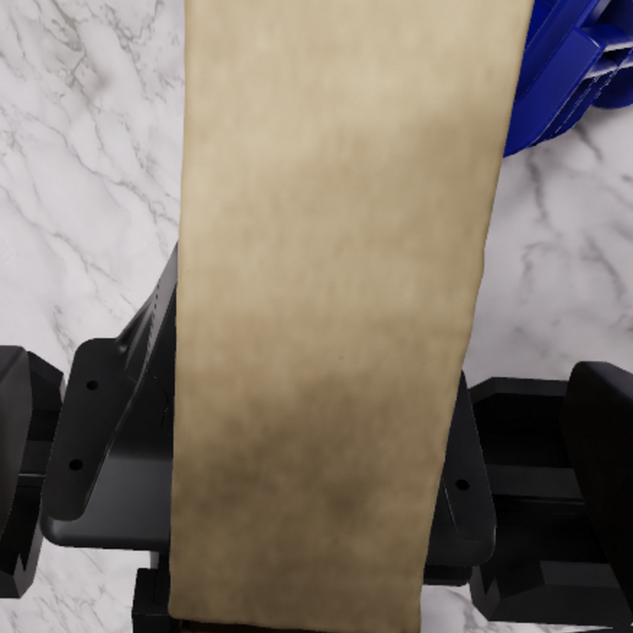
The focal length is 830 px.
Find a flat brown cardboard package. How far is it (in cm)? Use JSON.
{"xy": [272, 523], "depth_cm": 10.1}
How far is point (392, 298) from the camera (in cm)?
8.8
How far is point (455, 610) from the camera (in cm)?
47.0
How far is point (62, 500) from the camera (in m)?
0.178
